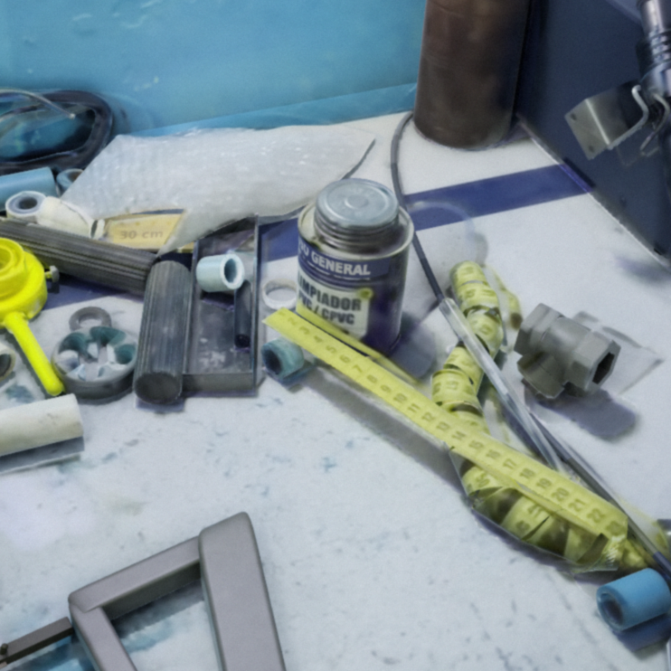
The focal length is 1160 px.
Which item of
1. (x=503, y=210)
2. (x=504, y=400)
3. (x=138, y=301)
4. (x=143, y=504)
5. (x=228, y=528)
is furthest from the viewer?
(x=503, y=210)

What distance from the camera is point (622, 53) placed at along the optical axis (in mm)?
740

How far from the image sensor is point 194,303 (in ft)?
2.294

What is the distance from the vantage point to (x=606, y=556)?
21.94 inches

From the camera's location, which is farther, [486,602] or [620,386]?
[620,386]

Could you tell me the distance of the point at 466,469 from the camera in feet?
1.956

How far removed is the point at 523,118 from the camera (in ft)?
2.823

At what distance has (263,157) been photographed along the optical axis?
2.473 ft

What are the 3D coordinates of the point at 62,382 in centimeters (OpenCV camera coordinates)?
(-15.1, 2.6, 63.6)

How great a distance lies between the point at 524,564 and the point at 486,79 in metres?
0.377

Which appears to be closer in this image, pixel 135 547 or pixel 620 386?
pixel 135 547

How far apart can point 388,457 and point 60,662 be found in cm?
20.1

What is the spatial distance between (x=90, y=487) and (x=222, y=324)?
13.9cm

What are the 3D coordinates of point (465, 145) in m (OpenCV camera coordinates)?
(0.094, -0.137, 0.841)

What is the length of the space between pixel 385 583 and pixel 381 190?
8.49 inches

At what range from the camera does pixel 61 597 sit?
21.43 inches

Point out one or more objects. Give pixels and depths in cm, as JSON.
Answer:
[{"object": "grey hacksaw", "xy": [230, 565], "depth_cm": 53.4}, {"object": "yellow measuring tape", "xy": [579, 529], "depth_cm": 56.6}]

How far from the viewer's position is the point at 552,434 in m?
0.642
